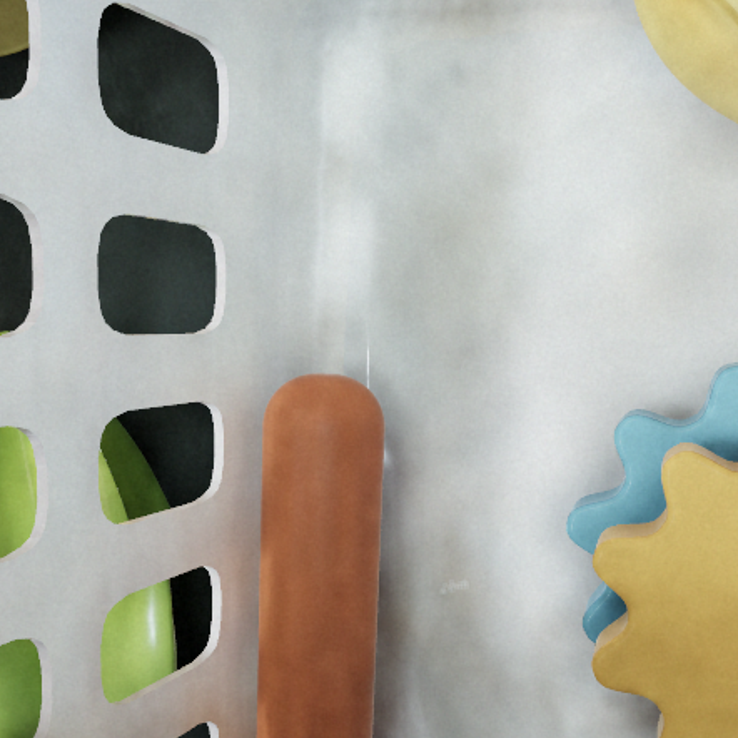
Along the camera's viewing axis, the yellow flower shaped toy seen at 730,707 is 5 inches out.
Pixel 7,513 is at a depth of 6 inches.
The range from the camera to the toy utensil seen at 338,538 is 5 inches.
The camera sees pixel 566,247 at a depth of 6 inches.
